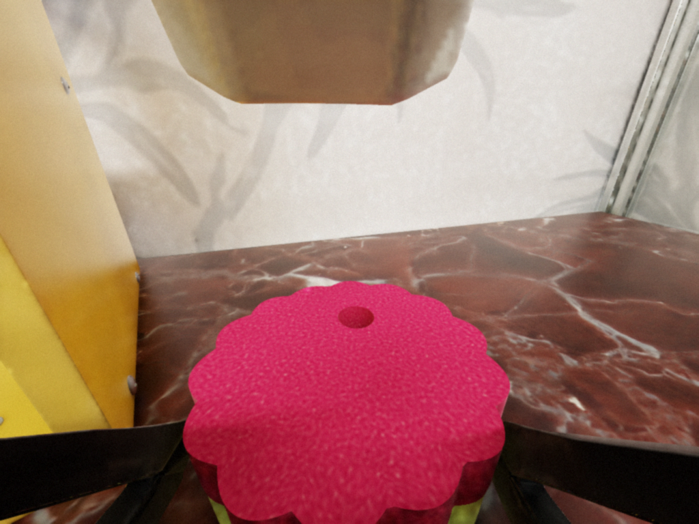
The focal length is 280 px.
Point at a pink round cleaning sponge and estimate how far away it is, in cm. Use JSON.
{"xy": [350, 362], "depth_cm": 9.5}
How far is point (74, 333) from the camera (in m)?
0.086
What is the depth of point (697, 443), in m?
0.106
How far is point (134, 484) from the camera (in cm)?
7.2
